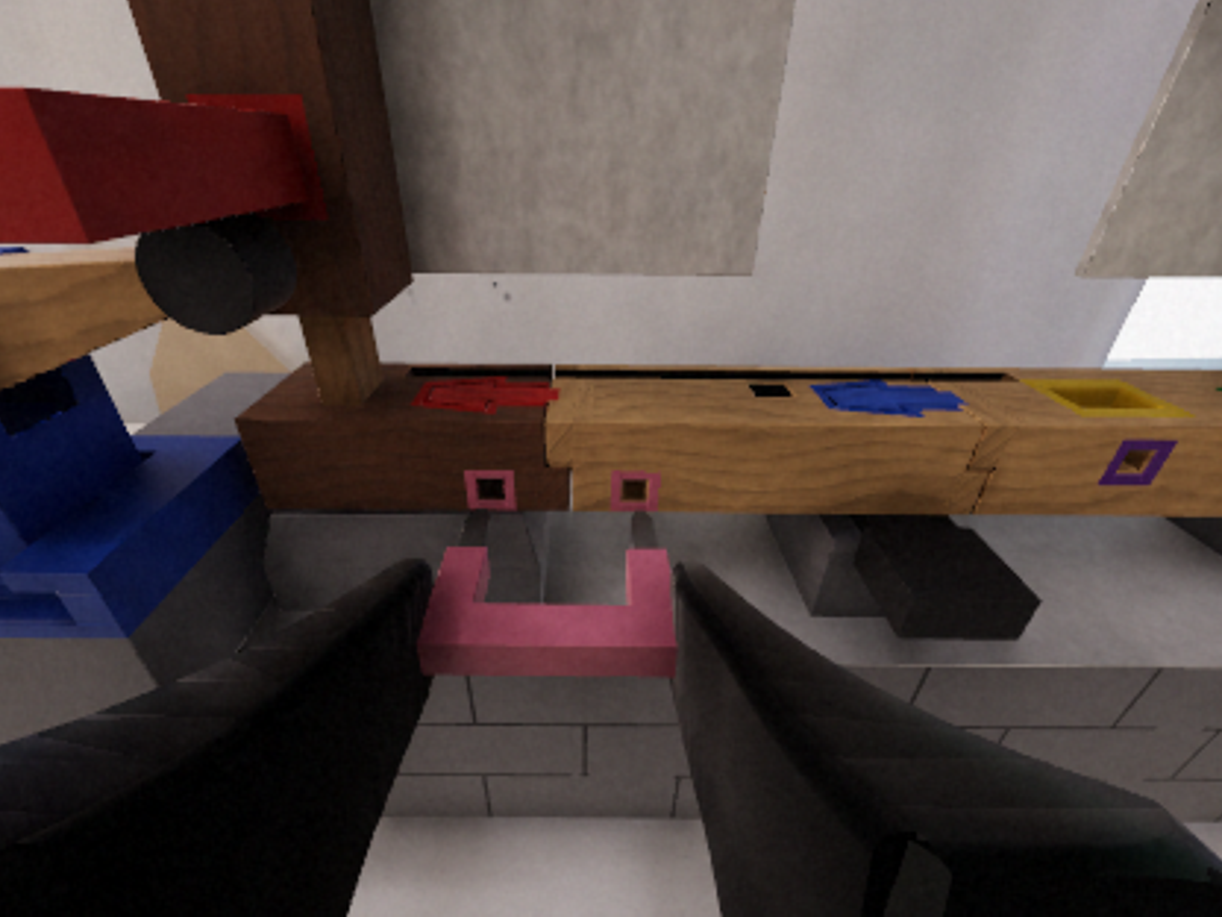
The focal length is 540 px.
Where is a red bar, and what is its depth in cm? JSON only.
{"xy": [16, 133], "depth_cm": 5.2}
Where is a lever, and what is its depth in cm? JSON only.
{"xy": [7, 318], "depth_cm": 8.7}
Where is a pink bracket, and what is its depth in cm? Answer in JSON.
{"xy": [562, 645], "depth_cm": 8.7}
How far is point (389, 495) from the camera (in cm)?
13.5
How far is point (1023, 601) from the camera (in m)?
0.109
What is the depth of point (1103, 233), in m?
0.137
